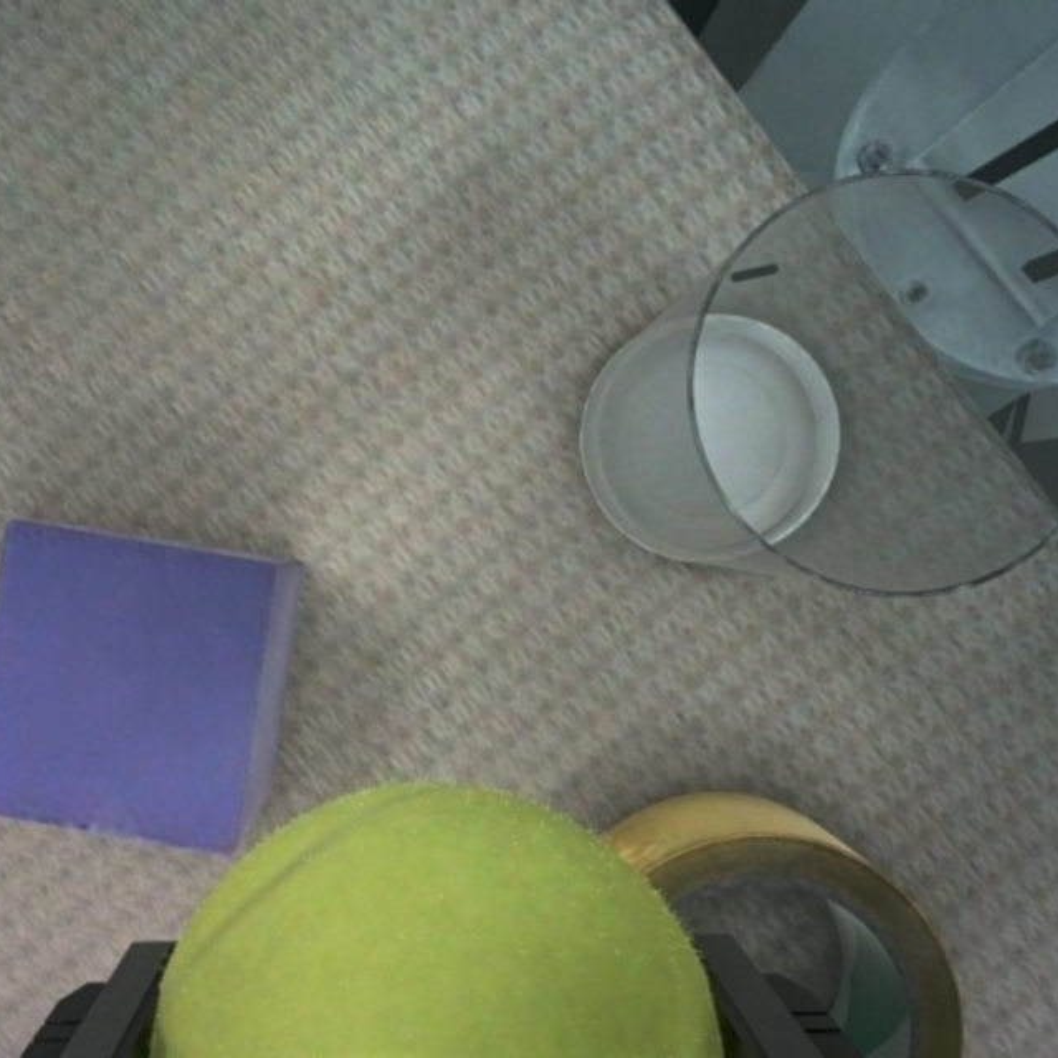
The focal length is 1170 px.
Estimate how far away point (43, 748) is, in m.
0.288
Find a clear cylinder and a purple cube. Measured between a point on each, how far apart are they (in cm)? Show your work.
Clear cylinder: at (956, 364), depth ~ 26.2 cm
Purple cube: at (189, 673), depth ~ 28.6 cm
Difference in the image plane ~ 19.0 cm
Depth difference = 28.6 - 26.2 = 2.4 cm
Distance = sqrt(difference in the image plane**2 + depth difference**2) = sqrt(19.0**2 + 2.4**2) = 19.2 cm
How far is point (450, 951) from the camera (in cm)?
11.0
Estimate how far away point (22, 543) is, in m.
0.285
